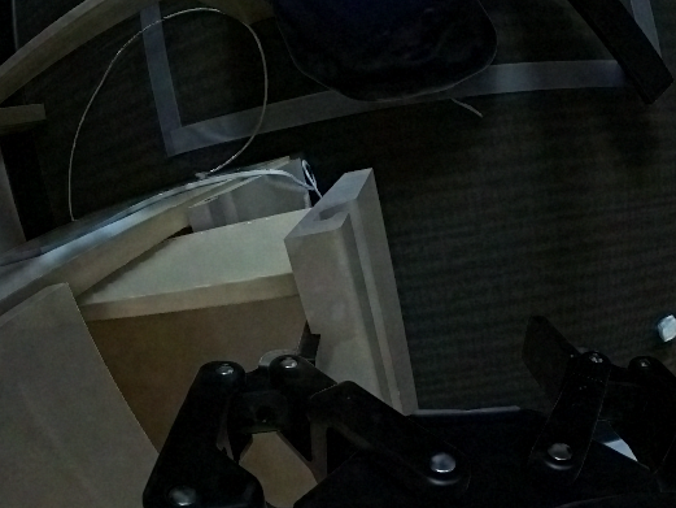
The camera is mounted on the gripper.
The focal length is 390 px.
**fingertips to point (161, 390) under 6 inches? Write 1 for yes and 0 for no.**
0

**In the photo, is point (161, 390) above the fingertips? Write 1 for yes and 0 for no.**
0

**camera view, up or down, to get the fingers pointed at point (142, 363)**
down

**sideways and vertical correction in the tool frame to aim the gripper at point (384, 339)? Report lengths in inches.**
left by 0.7 inches / down by 0.5 inches

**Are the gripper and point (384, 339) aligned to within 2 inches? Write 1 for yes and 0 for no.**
1

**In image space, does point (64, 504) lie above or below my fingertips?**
below

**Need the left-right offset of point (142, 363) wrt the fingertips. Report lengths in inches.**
left by 9.0 inches

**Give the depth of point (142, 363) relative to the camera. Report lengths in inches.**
about 12.5 inches

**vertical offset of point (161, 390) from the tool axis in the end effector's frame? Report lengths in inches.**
down by 5.4 inches

